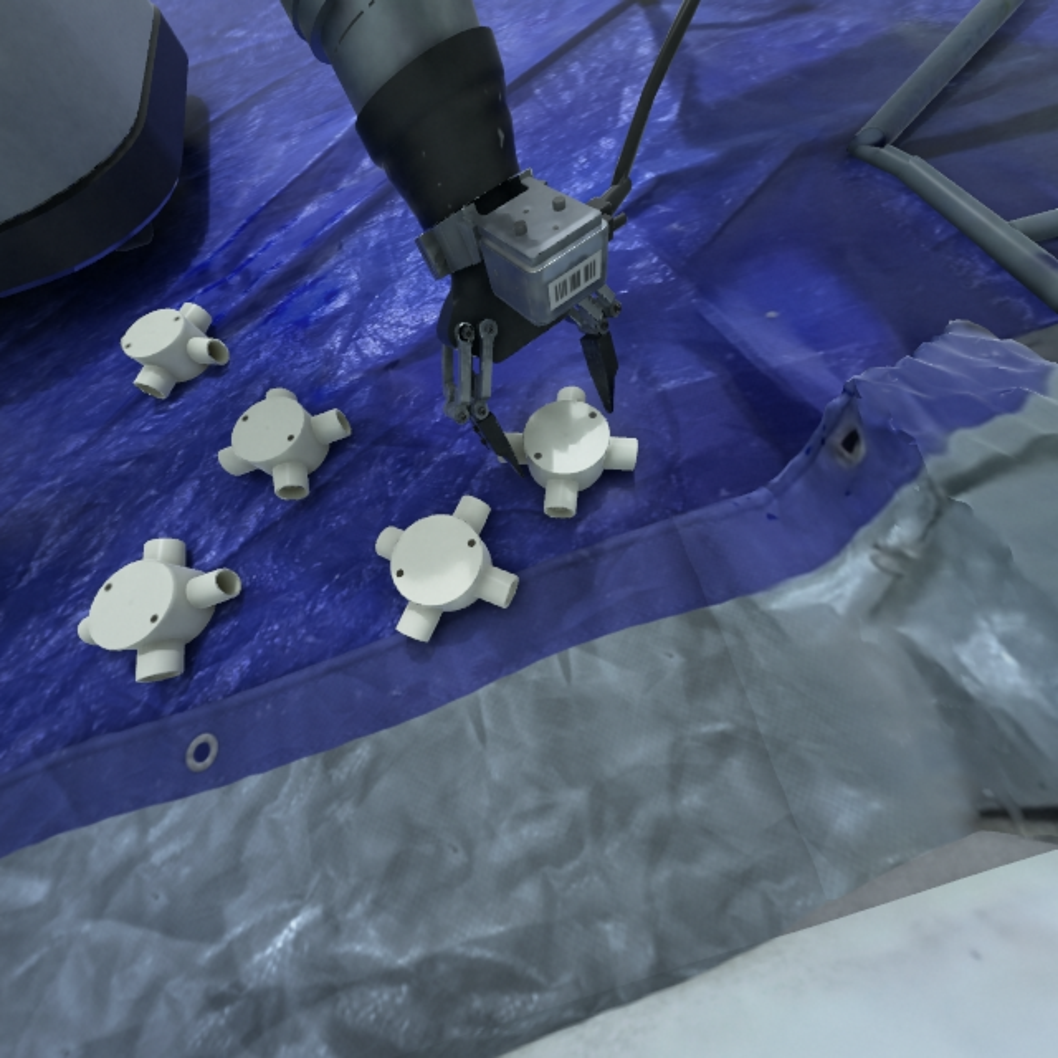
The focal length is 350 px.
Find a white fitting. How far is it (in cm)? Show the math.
Location: (554, 435)
Opposite edges: (539, 410), (595, 481)
Size in the image = √((595 - 539)² + (481 - 410)²) = 90 px
Actual size ≈ 7.1 cm
Depth = focal length × actual size / size in the image = 350 × 7.1 / 90 = 27.6 cm
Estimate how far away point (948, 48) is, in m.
0.377
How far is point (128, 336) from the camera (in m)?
0.360
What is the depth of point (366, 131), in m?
0.146
